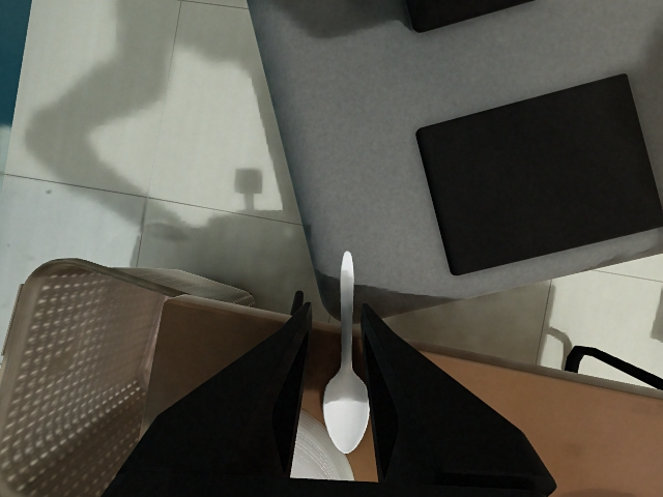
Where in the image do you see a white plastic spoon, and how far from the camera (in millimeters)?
(347,422), 112 millimeters

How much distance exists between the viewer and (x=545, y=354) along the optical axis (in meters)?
0.381

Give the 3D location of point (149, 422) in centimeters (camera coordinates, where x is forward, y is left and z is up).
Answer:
(12.3, 11.1, -10.7)

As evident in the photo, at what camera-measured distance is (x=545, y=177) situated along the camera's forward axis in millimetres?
189

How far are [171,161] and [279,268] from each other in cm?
31.1

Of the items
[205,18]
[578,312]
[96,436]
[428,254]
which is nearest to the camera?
[428,254]

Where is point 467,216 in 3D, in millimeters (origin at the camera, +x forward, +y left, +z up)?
(192, -130, 30)

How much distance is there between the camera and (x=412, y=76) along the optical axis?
0.200 m

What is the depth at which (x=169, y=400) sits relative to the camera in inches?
4.82

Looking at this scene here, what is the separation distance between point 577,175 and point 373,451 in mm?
287

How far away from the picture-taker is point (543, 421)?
0.114m

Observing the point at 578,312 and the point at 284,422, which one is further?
the point at 578,312

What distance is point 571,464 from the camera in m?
0.113

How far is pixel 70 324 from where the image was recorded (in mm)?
235

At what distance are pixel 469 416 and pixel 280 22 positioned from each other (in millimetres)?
324

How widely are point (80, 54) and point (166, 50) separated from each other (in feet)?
0.604

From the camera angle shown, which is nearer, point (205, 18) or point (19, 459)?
point (19, 459)

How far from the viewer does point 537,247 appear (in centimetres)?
18.9
